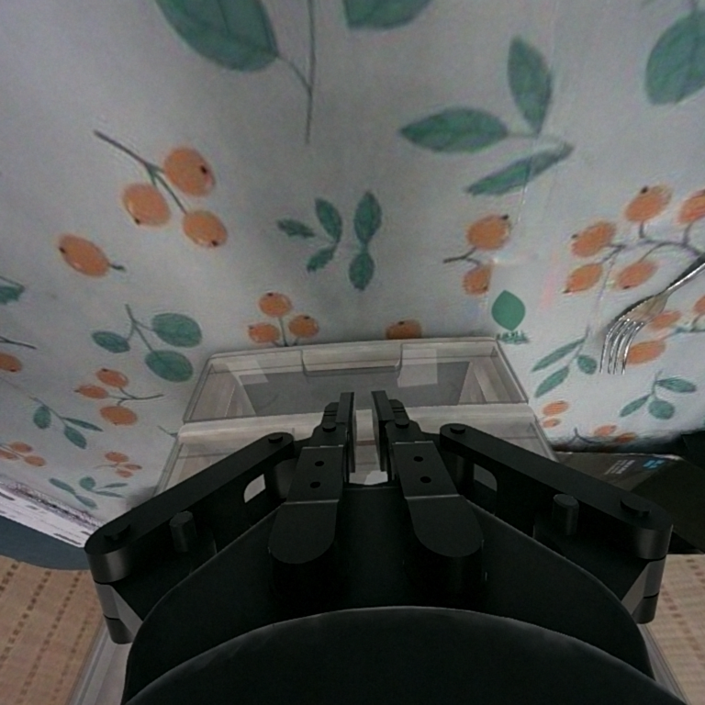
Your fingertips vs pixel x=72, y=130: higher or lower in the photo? lower
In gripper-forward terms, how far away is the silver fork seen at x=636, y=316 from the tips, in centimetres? 8 centimetres
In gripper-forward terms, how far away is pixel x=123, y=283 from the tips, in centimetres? 5 centimetres
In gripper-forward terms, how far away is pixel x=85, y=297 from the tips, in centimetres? 6 centimetres
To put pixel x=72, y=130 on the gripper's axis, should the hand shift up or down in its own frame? up
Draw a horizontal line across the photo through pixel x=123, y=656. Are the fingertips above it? yes
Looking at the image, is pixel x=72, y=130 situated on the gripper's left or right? left
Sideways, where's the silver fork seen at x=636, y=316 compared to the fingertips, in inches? right: 7 inches
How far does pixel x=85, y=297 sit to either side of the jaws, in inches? left: 7 inches
